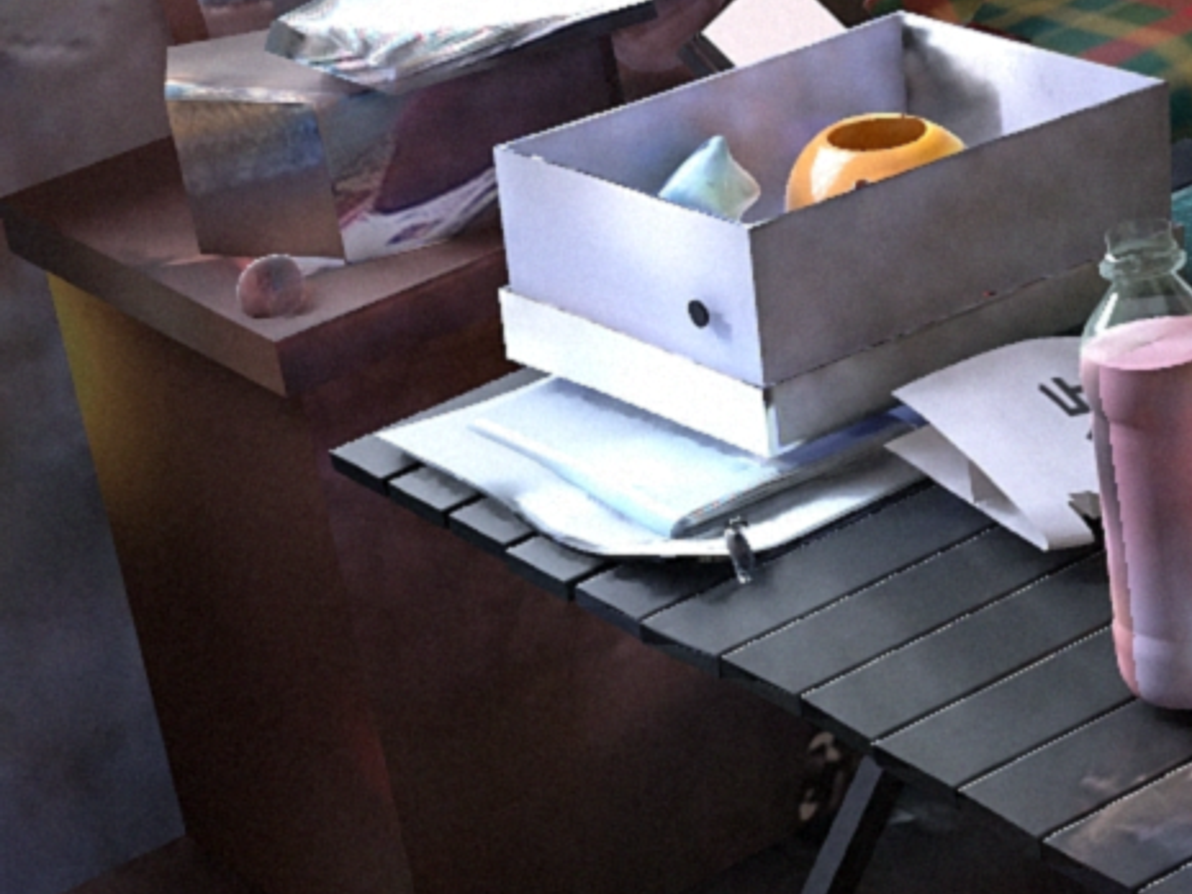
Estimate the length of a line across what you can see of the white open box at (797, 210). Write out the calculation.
Physical size ≈ 33.4 cm
Opposite edges: (537, 298), (1168, 86)
Size in the image = sqrt((1168 - 537)^2 + (298 - 86)^2) = 666 px
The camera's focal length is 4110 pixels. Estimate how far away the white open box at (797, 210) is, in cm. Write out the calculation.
Distance = focal length * physical size / size in the image = 4110 * 33.4 / 666 = 206.1 cm
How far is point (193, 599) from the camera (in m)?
2.558
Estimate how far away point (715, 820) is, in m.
2.565
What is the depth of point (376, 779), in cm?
242.7
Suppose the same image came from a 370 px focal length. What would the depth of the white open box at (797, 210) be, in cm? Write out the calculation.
Distance = focal length * physical size / size in the image = 370 * 33.4 / 666 = 18.6 cm
